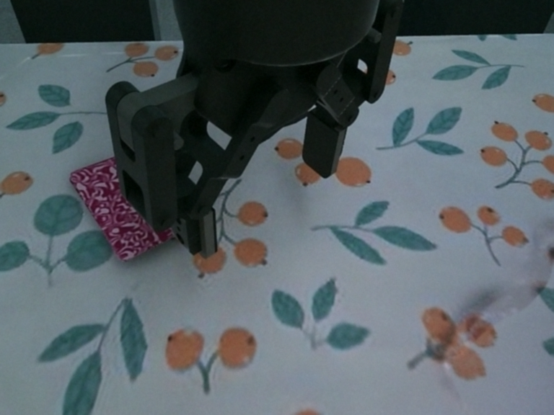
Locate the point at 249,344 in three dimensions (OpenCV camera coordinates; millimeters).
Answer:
(-15, 78, 299)

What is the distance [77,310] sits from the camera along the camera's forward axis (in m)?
0.308

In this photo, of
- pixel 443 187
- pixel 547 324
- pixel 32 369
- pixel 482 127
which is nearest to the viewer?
pixel 32 369

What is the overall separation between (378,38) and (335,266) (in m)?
0.149

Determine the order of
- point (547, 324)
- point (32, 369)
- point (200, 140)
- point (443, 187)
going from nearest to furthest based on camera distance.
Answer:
point (200, 140) < point (32, 369) < point (547, 324) < point (443, 187)

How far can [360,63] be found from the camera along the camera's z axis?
18.65 inches

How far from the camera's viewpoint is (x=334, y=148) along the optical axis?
282mm

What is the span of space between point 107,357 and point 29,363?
0.137ft

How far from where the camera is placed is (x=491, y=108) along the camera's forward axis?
0.442 m

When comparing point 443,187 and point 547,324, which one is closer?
point 547,324

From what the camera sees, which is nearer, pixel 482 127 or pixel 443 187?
pixel 443 187

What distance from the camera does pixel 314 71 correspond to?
0.697 ft

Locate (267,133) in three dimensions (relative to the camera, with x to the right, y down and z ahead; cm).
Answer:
(-0.4, -3.2, 22.9)

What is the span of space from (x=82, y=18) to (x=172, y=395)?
45.2 cm

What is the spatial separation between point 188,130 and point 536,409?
0.766 feet

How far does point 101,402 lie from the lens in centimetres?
27.5

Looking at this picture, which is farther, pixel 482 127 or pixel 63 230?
pixel 482 127

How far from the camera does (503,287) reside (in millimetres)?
330

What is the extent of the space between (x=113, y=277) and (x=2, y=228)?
0.283ft

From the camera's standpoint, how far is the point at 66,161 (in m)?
0.383

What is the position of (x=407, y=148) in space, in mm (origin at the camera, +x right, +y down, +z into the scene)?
(101, -45, 406)

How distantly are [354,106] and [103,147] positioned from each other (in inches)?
8.34

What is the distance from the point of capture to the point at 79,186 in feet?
1.184
